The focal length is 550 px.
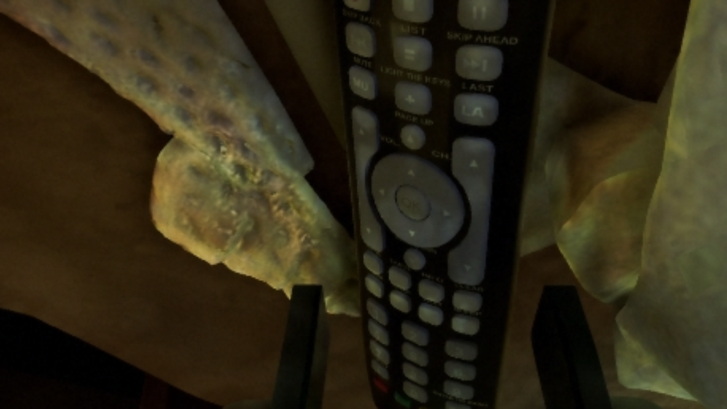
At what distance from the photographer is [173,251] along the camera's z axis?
184 millimetres

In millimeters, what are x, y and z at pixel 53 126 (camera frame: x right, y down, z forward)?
(-80, -20, 148)

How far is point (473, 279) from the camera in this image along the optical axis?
0.449 feet

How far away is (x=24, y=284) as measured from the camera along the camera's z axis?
18.5 cm

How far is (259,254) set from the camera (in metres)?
0.165

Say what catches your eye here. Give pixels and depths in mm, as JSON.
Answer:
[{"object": "black remote control", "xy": [415, 133], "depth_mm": 122}]

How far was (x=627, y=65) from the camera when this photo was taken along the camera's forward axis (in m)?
0.157

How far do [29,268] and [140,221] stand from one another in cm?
4.1

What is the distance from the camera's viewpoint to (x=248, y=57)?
13.6 centimetres

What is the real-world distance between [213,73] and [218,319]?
4.23 inches

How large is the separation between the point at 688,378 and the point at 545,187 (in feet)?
0.217

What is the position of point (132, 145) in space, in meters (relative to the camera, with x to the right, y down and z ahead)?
(-0.062, -0.016, 0.155)

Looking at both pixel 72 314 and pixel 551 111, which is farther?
pixel 72 314

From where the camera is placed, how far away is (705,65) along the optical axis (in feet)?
0.278

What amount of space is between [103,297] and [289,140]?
0.095 meters

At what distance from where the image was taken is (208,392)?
0.243 metres

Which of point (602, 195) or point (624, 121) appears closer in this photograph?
point (602, 195)

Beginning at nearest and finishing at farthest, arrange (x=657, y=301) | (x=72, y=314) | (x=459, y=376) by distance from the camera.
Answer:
1. (x=657, y=301)
2. (x=459, y=376)
3. (x=72, y=314)
